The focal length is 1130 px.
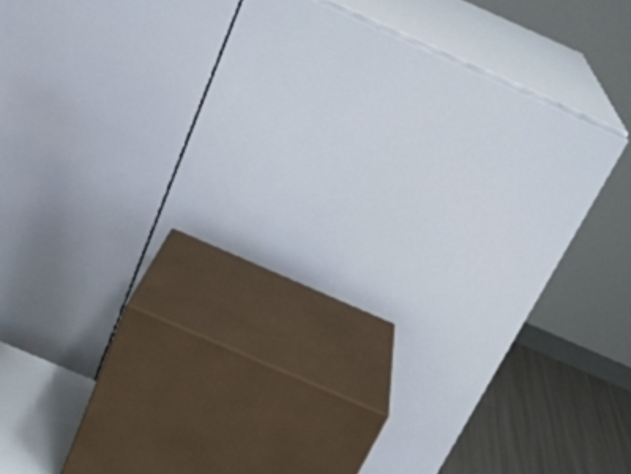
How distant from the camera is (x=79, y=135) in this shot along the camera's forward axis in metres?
1.251

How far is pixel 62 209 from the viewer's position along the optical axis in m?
1.284

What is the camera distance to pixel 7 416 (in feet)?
3.809

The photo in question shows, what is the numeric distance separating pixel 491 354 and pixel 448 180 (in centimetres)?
21.3

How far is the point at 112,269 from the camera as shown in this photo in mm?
1305

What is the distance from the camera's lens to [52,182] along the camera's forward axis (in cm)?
127.4

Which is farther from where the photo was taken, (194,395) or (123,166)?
(123,166)

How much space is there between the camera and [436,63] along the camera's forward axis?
1189mm

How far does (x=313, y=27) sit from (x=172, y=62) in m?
0.154

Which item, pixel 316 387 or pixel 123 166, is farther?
pixel 123 166

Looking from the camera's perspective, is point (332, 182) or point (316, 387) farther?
point (332, 182)

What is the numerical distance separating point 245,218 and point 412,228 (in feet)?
0.609

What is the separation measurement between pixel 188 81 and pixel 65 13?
14.6cm

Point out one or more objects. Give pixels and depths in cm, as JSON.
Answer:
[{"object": "cardboard carton", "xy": [194, 406], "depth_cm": 104.4}]

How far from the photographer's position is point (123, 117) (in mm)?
1240

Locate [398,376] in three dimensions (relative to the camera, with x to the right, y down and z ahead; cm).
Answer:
(9.6, 16.3, 132.0)

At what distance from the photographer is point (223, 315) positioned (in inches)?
42.09

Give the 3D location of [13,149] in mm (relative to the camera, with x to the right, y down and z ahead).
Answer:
(-337, -98, 1264)
